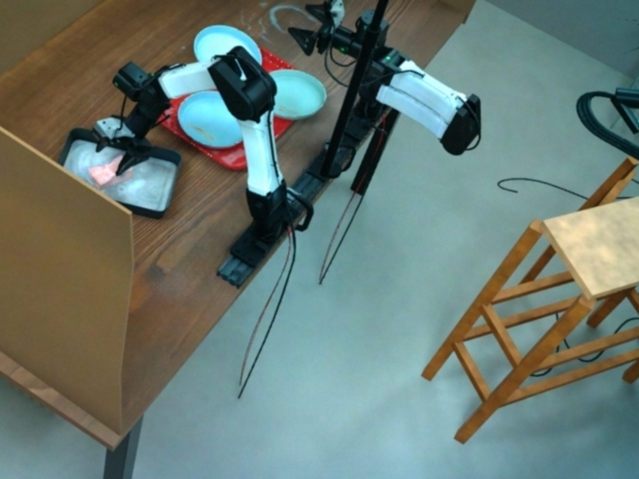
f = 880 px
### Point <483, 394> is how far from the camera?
2.51 metres

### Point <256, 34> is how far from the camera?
2.42 metres

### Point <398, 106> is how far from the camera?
2.19 metres

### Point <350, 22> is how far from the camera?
2.55 metres

